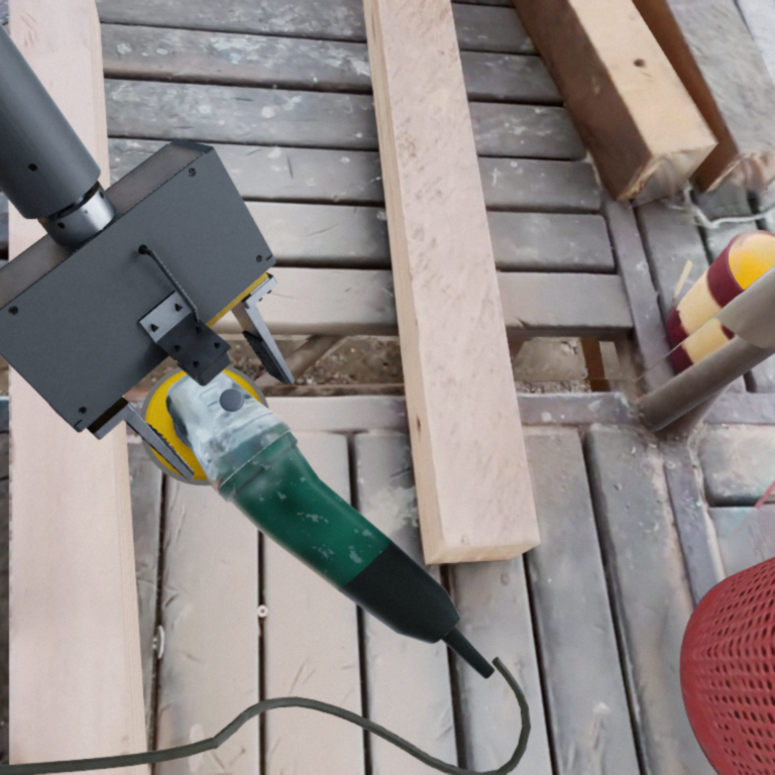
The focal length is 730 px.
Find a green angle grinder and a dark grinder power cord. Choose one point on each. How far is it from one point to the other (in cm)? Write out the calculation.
Green angle grinder: at (359, 565), depth ≈ 52.9 cm
Dark grinder power cord: at (87, 765), depth ≈ 42.2 cm
Gap in the image plane ≈ 18.1 cm
Depth gap = 52.9 - 42.2 = 10.7 cm
Straight-line distance = sqrt(gap in the image plane^2 + depth gap^2) = sqrt(18.1^2 + 10.7^2) = 21.0 cm
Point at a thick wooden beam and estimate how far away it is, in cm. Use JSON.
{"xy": [447, 390], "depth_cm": 57.0}
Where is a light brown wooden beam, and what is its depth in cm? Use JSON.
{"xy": [628, 81], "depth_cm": 74.4}
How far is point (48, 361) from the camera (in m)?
0.381
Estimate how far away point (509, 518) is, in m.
0.534
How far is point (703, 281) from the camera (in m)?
0.649
